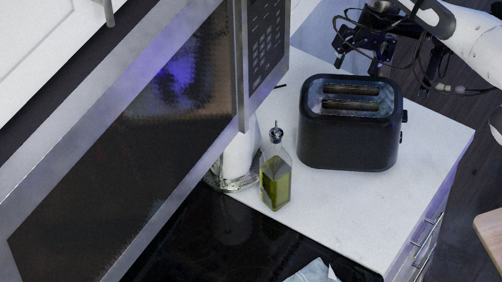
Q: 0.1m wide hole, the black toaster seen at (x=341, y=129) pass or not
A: nope
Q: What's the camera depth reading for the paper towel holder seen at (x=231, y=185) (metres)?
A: about 2.39m
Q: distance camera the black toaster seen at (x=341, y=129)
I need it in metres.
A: about 2.31m
